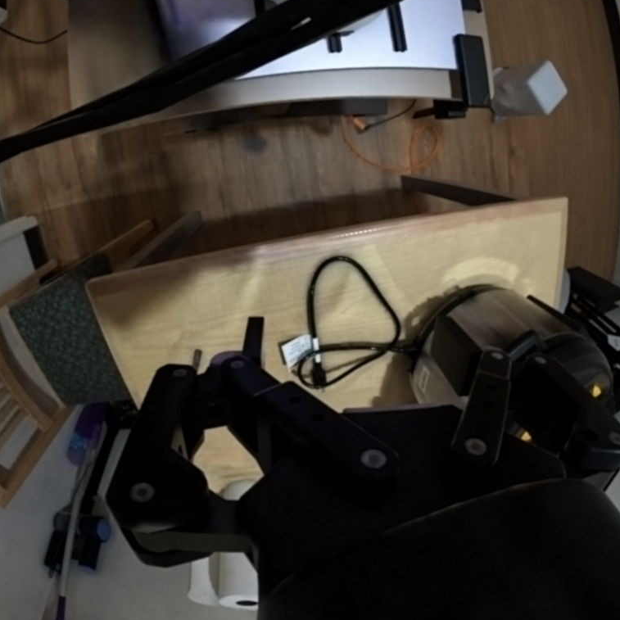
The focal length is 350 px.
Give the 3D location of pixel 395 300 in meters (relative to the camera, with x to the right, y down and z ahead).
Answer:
(0.143, -0.014, 0.573)

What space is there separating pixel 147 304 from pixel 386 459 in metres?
0.53

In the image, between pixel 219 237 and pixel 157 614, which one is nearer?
pixel 157 614

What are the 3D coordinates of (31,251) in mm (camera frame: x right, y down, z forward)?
(-1090, -201, 1061)

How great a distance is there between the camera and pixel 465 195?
0.85 metres

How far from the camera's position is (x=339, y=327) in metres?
0.58

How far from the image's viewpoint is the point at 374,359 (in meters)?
0.60

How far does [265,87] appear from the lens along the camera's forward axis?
36.7 cm

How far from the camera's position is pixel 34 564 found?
67.9 cm

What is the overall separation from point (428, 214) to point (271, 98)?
30.8 cm

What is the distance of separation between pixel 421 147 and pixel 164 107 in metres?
1.34

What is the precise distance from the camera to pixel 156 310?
1.724 ft

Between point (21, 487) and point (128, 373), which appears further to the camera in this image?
point (21, 487)

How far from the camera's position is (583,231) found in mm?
1452

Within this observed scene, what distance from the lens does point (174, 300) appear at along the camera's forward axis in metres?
0.52

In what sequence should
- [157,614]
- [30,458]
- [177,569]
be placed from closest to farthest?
[157,614] → [30,458] → [177,569]

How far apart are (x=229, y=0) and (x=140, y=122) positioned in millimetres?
192
